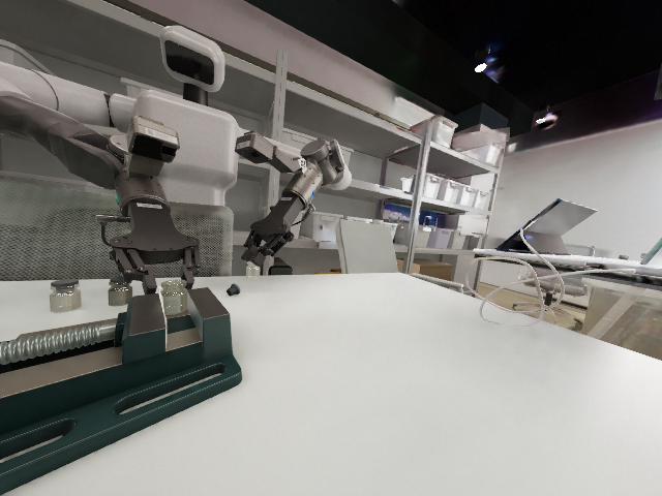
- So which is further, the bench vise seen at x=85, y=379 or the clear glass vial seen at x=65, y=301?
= clear glass vial
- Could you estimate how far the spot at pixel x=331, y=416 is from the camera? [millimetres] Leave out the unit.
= 132
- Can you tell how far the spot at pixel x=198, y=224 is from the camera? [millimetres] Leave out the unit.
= 436
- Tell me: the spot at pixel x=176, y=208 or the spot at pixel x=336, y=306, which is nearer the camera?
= spot at pixel x=336, y=306
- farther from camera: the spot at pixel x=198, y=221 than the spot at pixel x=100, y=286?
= Yes
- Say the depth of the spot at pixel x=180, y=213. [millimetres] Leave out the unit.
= 436
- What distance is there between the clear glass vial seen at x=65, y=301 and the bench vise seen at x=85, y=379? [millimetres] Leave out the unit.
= 187
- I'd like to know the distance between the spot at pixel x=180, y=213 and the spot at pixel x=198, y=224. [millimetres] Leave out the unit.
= 46
